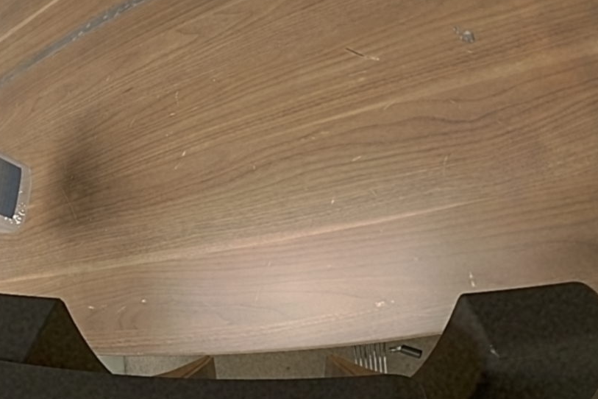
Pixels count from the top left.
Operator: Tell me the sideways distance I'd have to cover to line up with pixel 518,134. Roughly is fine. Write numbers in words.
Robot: Twenty-two centimetres to the right.
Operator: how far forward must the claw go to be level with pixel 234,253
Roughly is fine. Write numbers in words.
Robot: Twenty-nine centimetres.
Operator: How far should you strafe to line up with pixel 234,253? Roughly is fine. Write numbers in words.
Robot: Four centimetres to the left.
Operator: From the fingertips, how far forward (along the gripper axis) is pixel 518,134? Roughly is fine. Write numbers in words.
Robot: Twenty-five centimetres.
